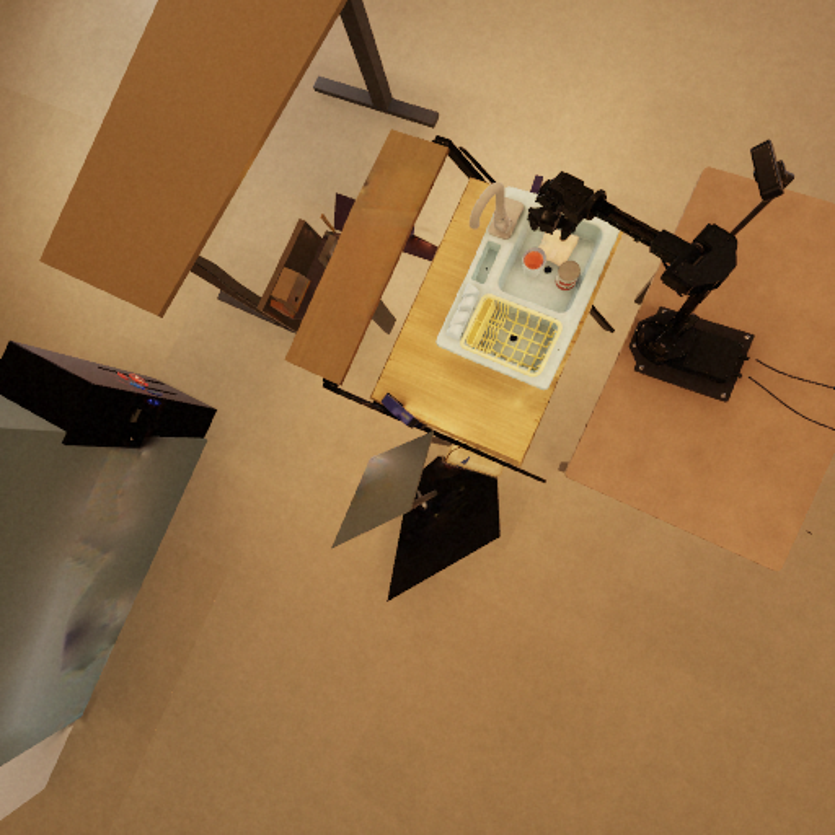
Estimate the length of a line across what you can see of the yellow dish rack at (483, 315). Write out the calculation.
Real span ≈ 18.5 cm
Edges: (471, 318), (551, 351)
Span in the image = √((551 − 471)² + (351 − 318)²) = 87 px
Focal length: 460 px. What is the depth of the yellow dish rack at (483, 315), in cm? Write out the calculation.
Depth = focal length × real span / span in the image = 460 × 18.5 / 87 = 97.8 cm
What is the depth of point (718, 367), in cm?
97.7
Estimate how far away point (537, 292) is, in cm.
105.4
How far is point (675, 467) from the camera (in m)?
1.015
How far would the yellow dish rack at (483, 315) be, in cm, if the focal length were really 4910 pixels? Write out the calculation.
Depth = focal length × real span / span in the image = 4910 × 18.5 / 87 = 1044.1 cm
